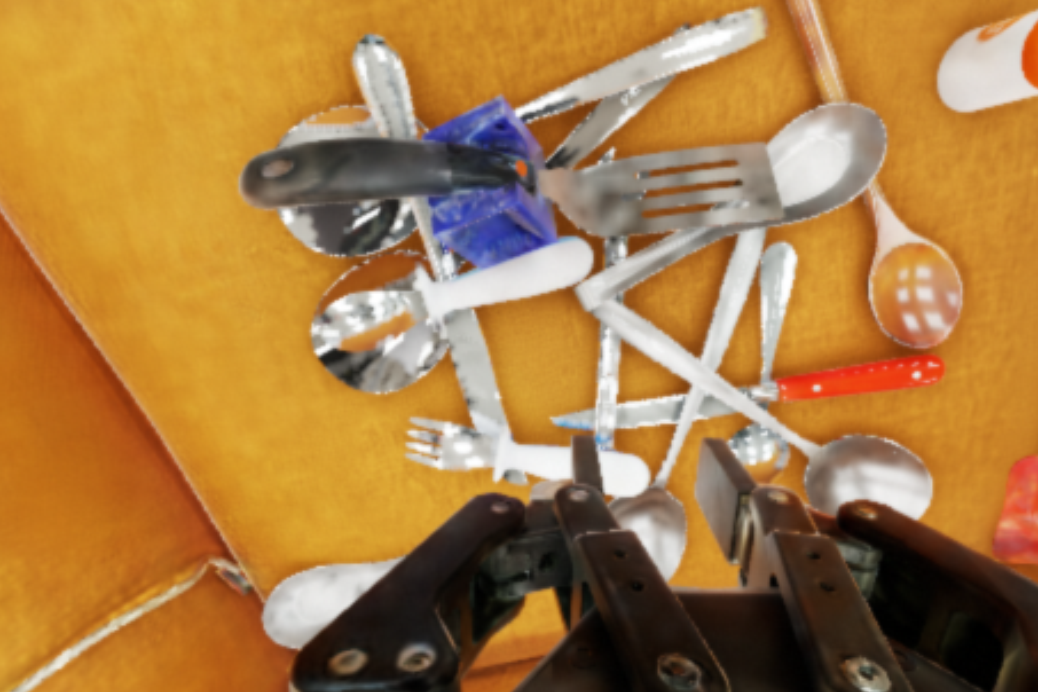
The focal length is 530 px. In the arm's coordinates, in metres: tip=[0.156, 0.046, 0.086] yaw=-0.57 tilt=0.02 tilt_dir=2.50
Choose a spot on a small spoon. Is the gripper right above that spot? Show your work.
Small spoon: pixel (775, 301)
Going straight down, the gripper lands at: (611, 367)
Gap right in the image ≈ 0.084 m
Gap up in the image ≈ 0.038 m
Image right, in the arm's axes = (cos(yaw), sin(yaw)) = (cos(-0.57), sin(-0.57)) = (0.842, -0.540)
Image up, in the arm's axes = (-sin(yaw), cos(yaw)) = (0.540, 0.842)
Move = gap right × image right + gap up × image up = 0.084 × (0.842, -0.540) + 0.038 × (0.540, 0.842) = (0.091, -0.013) m
Target = tip + move = (0.156, 0.046) + (0.091, -0.013) = (0.247, 0.033) m
Length of the move = √(0.091² + (-0.013)²) = 0.092 m
Lined up (within 0.02 m)? 0.092 ≥ 0.02, so no
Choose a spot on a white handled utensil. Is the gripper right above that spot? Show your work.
White handled utensil: pixel (363, 321)
Going straight down, the gripper lands at: (611, 367)
Gap right in the image ≈ -0.117 m
Gap up in the image ≈ 0.028 m
Image right, in the arm's axes = (cos(yaw), sin(yaw)) = (cos(-0.57), sin(-0.57)) = (0.842, -0.540)
Image up, in the arm's axes = (-sin(yaw), cos(yaw)) = (0.540, 0.842)
Move = gap right × image right + gap up × image up = -0.117 × (0.842, -0.540) + 0.028 × (0.540, 0.842) = (-0.083, 0.087) m
Target = tip + move = (0.156, 0.046) + (-0.083, 0.087) = (0.073, 0.133) m
Length of the move = √((-0.083)² + 0.087²) = 0.120 m
Lined up (within 0.02 m)? 0.120 ≥ 0.02, so no
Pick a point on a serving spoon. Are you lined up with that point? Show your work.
Serving spoon: pixel (855, 454)
Going straight down, the gripper lands at: (611, 367)
Gap right in the image ≈ 0.149 m
Gap up in the image ≈ -0.051 m
Image right, in the arm's axes = (cos(yaw), sin(yaw)) = (cos(-0.57), sin(-0.57)) = (0.842, -0.540)
Image up, in the arm's axes = (-sin(yaw), cos(yaw)) = (0.540, 0.842)
Move = gap right × image right + gap up × image up = 0.149 × (0.842, -0.540) + (-0.051) × (0.540, 0.842) = (0.098, -0.123) m
Target = tip + move = (0.156, 0.046) + (0.098, -0.123) = (0.254, -0.077) m
Length of the move = √(0.098² + (-0.123)²) = 0.157 m
Lined up (within 0.02 m)? 0.157 ≥ 0.02, so no
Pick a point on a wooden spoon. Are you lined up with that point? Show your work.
Wooden spoon: pixel (922, 312)
Going straight down, the gripper lands at: (611, 367)
Gap right in the image ≈ 0.162 m
Gap up in the image ≈ 0.035 m
Image right, in the arm's axes = (cos(yaw), sin(yaw)) = (cos(-0.57), sin(-0.57)) = (0.842, -0.540)
Image up, in the arm's axes = (-sin(yaw), cos(yaw)) = (0.540, 0.842)
Move = gap right × image right + gap up × image up = 0.162 × (0.842, -0.540) + 0.035 × (0.540, 0.842) = (0.155, -0.058) m
Target = tip + move = (0.156, 0.046) + (0.155, -0.058) = (0.311, -0.012) m
Length of the move = √(0.155² + (-0.058)²) = 0.165 m
Lined up (within 0.02 m)? 0.165 ≥ 0.02, so no
